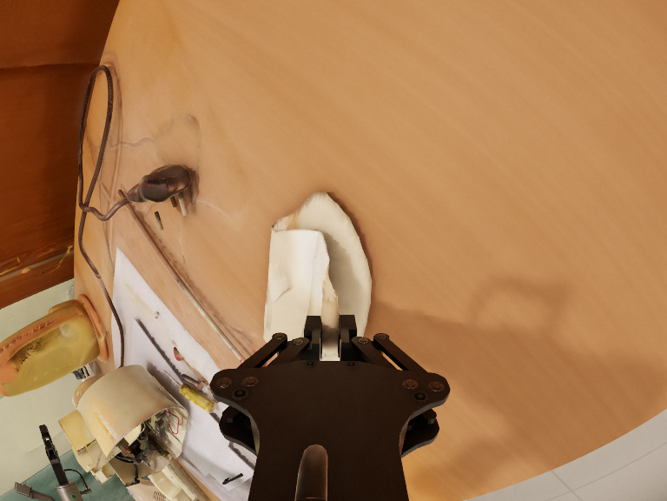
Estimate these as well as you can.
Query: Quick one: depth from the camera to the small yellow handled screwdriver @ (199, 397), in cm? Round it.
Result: 36 centimeters
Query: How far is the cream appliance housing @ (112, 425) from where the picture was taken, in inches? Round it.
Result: 12 inches
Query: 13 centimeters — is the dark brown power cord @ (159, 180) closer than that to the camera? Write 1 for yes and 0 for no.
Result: 0
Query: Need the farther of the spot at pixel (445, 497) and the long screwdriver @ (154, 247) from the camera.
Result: the long screwdriver @ (154, 247)
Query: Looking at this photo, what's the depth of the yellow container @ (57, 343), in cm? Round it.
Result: 46 centimeters
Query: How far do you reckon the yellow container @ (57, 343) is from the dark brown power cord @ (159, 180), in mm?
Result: 478 millimeters
